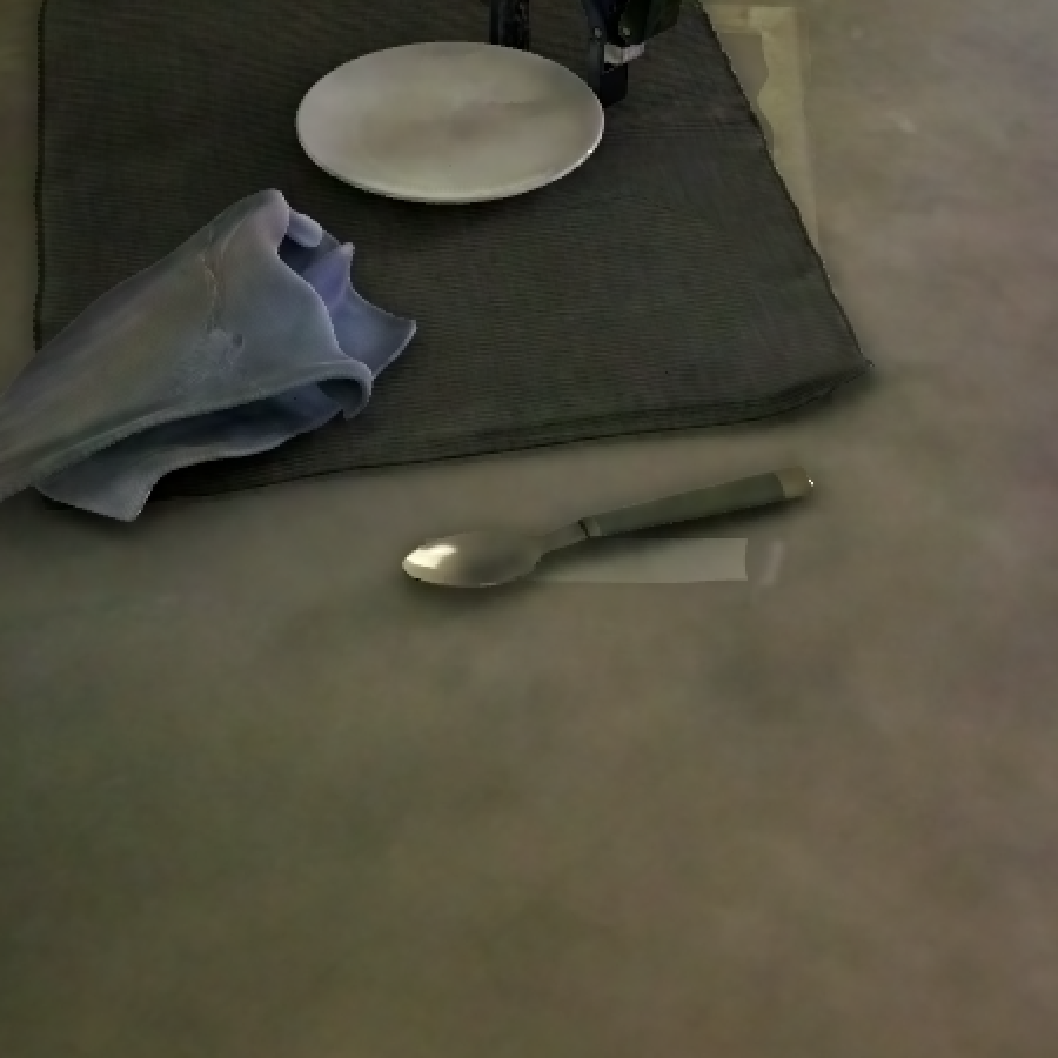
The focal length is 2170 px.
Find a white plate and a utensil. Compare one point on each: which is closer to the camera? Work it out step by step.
White plate: pixel (422, 128), depth ≈ 99.8 cm
Utensil: pixel (424, 565), depth ≈ 78.5 cm
Comparison: 78.5 < 99.8
Answer: utensil
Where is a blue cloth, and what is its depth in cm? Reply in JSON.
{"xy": [224, 358], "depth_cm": 82.6}
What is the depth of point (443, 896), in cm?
68.3
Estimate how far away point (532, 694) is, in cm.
75.0
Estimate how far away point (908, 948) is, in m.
0.68
